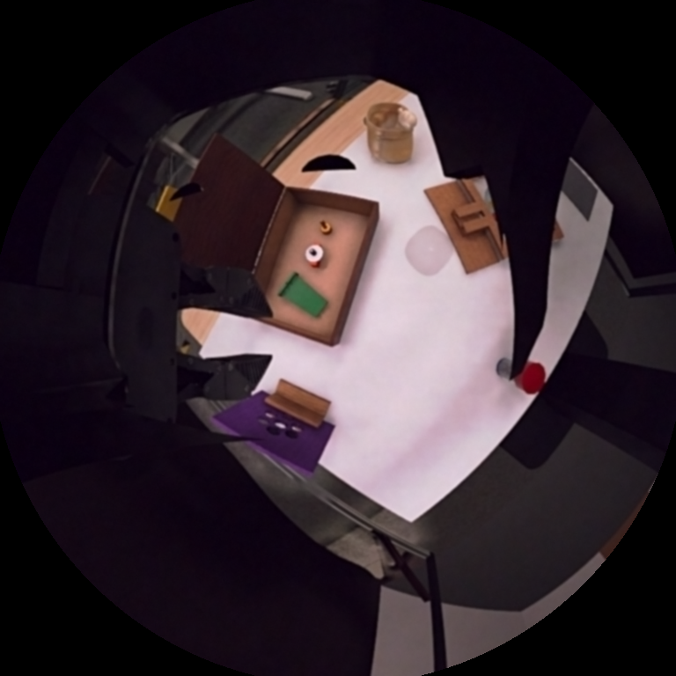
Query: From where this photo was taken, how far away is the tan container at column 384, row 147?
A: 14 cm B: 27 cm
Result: B
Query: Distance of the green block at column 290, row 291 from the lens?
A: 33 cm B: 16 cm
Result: A
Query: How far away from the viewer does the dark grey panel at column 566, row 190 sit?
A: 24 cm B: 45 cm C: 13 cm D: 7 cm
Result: A
